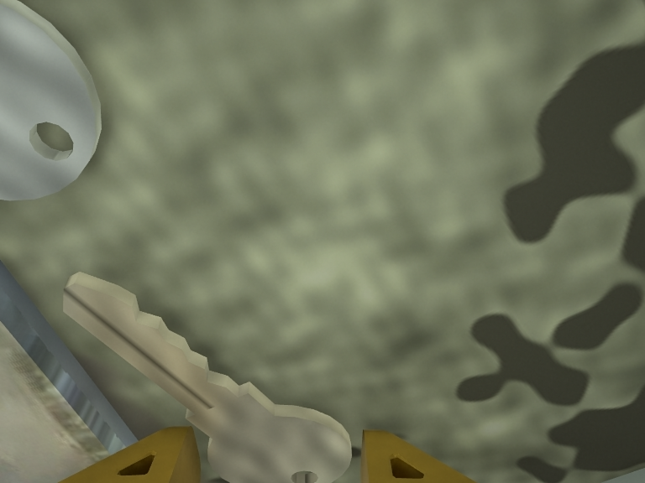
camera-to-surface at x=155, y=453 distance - 9.7 centimetres
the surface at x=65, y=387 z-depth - 9.2 centimetres
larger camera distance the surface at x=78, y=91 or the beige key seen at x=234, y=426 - The beige key seen at x=234, y=426
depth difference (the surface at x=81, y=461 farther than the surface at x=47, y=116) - 3.3 centimetres
